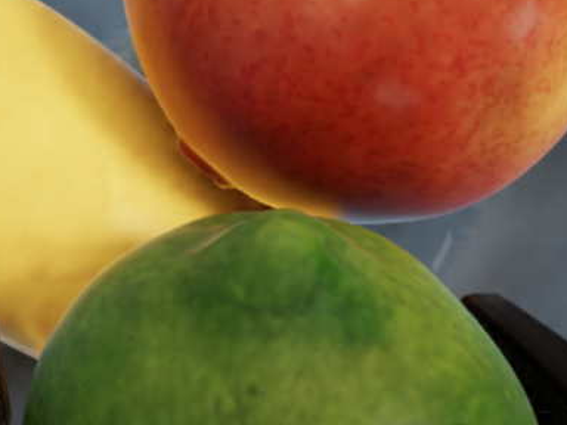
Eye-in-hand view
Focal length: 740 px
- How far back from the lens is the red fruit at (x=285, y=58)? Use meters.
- 0.092 m
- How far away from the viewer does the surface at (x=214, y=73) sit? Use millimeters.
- 99 mm
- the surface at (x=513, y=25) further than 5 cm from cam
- yes
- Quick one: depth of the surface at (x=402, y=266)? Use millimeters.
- 85 mm
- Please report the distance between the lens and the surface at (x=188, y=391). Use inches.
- 2.8 in
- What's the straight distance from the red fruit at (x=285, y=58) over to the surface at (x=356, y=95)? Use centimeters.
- 1.0 cm
